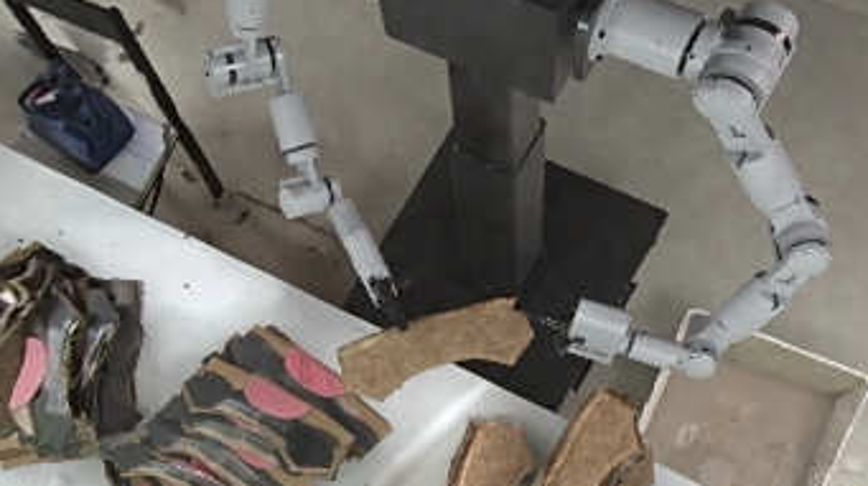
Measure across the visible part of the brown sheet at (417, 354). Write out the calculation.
Real size: about 34.4 cm
Edge pixels: (341, 376), (529, 323)
Size in pixels = sqrt((529 - 341)^2 + (376 - 323)^2) = 195 px
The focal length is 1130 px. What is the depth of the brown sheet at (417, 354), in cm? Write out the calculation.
Depth = focal length * real size / size in pixels = 1130 * 34.4 / 195 = 199.3 cm
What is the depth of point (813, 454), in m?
2.706
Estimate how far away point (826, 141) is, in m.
2.934
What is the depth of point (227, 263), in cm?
234.2
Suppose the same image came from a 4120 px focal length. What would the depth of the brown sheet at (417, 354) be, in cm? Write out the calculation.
Depth = focal length * real size / size in pixels = 4120 * 34.4 / 195 = 726.8 cm
